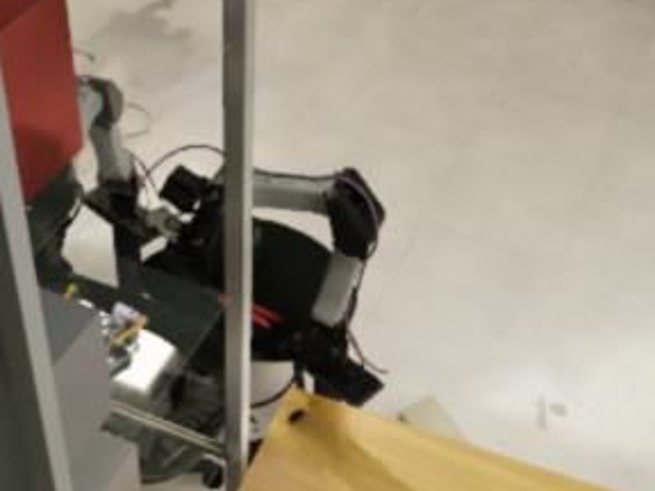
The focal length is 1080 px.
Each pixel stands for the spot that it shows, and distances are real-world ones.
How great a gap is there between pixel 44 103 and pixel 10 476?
1.298 feet

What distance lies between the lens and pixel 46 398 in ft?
3.087

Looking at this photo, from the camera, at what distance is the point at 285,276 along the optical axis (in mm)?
2300

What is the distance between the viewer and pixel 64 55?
2.945 feet

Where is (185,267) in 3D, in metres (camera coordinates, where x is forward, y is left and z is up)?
(1.973, 0.264, -0.039)

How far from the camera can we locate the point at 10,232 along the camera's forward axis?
31.43 inches

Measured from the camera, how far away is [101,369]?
1168 mm

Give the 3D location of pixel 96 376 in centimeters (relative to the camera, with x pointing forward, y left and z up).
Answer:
(116.2, 25.1, -14.1)

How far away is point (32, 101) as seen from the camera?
2.868ft

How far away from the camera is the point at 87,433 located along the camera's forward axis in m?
1.187

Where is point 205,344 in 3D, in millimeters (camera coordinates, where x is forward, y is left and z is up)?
(2086, 239, -191)

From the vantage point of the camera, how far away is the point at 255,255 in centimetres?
232.2

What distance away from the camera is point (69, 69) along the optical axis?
0.911m
